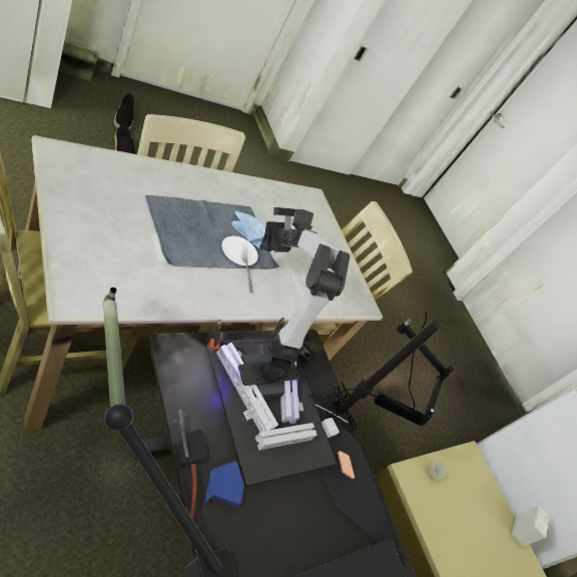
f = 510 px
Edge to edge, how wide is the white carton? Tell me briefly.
The width of the white carton is about 0.17 m.

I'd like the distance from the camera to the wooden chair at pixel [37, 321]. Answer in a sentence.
The camera sees the wooden chair at pixel [37, 321] at a depth of 1.64 m.

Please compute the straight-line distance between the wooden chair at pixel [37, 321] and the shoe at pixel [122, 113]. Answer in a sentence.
The straight-line distance between the wooden chair at pixel [37, 321] and the shoe at pixel [122, 113] is 1.91 m.

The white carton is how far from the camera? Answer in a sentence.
Relative to the camera, the white carton sits at a depth of 2.10 m.

